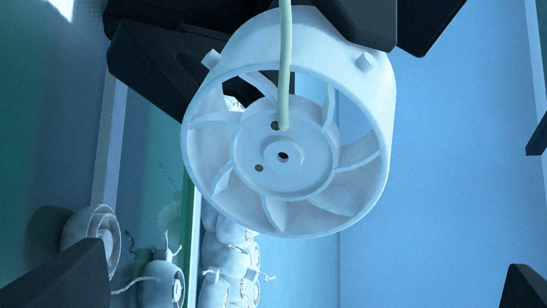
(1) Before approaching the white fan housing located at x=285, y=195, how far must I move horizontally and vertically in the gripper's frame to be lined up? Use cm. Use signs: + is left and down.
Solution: 0.7, 1.8
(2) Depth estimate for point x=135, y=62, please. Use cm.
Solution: 21.9
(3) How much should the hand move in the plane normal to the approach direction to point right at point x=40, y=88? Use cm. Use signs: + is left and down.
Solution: 21.1, 14.9
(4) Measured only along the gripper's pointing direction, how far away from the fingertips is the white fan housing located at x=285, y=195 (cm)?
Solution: 4.7
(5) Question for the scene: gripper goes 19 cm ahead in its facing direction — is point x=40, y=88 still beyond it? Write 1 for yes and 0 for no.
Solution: 1
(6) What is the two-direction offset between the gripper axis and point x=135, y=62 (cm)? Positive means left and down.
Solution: 6.0, 1.2
